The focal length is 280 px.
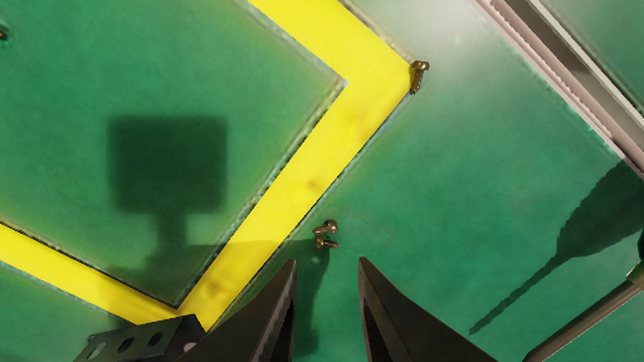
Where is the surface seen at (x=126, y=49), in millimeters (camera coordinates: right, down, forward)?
(-78, -52, 109)

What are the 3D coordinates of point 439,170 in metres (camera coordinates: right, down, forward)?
(0.055, -0.005, 0.128)

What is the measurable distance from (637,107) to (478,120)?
6.5 centimetres

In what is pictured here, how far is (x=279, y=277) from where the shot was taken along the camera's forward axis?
89mm

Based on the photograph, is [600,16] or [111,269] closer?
[600,16]

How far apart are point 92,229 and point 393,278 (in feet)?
0.505

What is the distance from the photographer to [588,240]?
142 millimetres

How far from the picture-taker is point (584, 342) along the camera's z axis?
166mm

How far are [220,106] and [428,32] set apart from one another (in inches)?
3.52

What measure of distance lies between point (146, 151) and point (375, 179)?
0.104 metres

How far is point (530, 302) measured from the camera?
155 millimetres

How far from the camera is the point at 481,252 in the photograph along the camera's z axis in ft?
0.471

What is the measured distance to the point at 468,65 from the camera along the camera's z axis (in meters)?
0.113

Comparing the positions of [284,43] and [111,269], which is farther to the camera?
[111,269]

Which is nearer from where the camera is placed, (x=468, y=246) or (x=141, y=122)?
(x=141, y=122)

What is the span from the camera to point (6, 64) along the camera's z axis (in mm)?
111

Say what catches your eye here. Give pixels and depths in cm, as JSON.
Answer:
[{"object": "small screw", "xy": [419, 67], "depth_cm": 10.8}]

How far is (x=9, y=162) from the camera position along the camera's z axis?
4.88 inches
